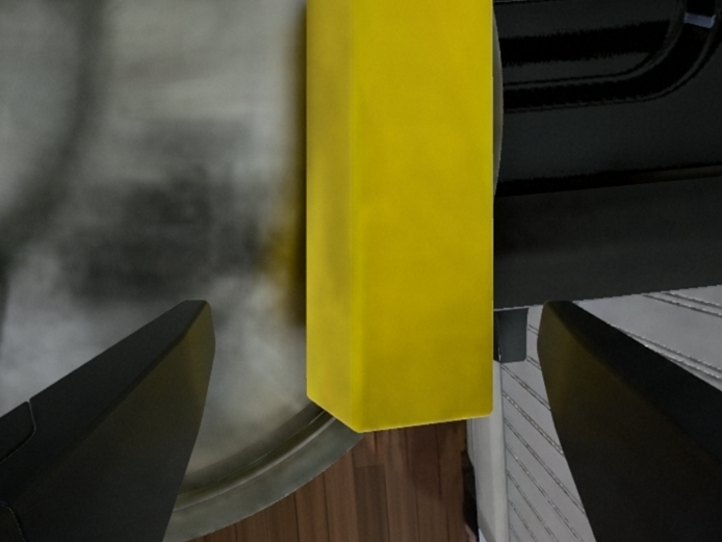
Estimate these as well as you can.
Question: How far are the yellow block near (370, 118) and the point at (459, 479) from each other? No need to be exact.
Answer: 115 centimeters

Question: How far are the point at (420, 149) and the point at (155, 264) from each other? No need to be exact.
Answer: 6 centimeters

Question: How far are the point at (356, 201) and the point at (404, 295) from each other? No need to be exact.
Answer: 2 centimeters

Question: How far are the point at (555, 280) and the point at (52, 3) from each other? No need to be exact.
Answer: 12 centimeters

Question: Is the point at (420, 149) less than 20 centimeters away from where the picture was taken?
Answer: yes

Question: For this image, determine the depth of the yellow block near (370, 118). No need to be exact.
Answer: 10 centimeters

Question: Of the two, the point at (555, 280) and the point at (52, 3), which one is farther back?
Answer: the point at (555, 280)

